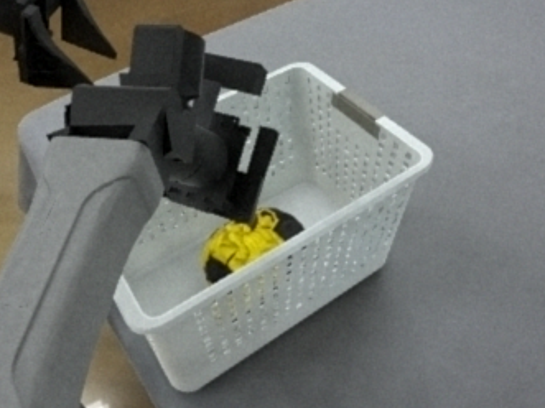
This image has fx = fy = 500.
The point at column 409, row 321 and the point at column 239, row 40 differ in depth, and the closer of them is the point at column 409, row 321.
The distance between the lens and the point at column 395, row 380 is 65 cm.
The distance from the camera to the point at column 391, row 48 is 114 cm.
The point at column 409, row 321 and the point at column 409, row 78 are 57 cm apart.
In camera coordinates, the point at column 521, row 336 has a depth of 68 cm.
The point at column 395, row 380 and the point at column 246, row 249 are 25 cm apart.
